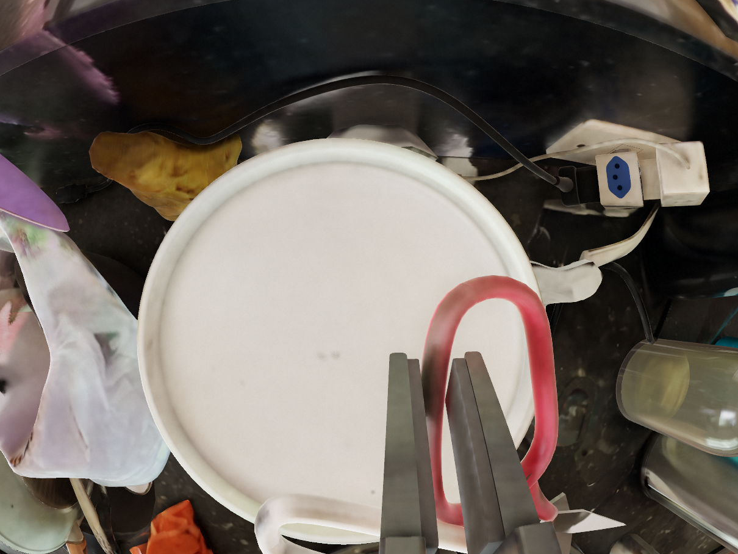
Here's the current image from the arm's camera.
> How far from the camera would you say the white plastic bag @ (562, 281) is?
22.7 centimetres
> Guess how far the spot at (332, 189) is from the lens.
16.3 centimetres
> Let me know how far beyond the spot at (354, 306) the corked glass bottle @ (676, 383) sits along the viewing direction.
8.4 centimetres
> Estimate the real-world distance between the white plastic bag @ (562, 281) and the corked glass bottle @ (676, 383).
16.7 centimetres
